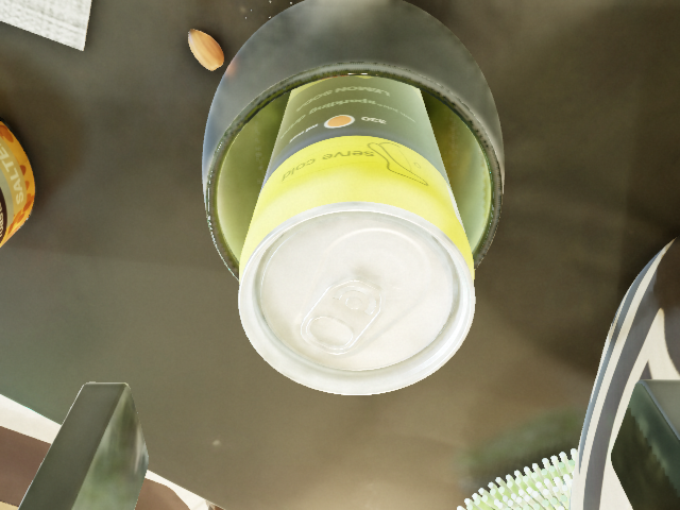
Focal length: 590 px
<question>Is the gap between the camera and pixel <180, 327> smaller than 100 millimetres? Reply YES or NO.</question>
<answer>NO</answer>
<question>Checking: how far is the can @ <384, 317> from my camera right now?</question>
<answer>139 millimetres</answer>
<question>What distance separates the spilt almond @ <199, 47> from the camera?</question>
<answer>248 millimetres</answer>
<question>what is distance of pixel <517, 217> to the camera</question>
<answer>298 millimetres</answer>
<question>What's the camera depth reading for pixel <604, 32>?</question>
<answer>251 millimetres</answer>
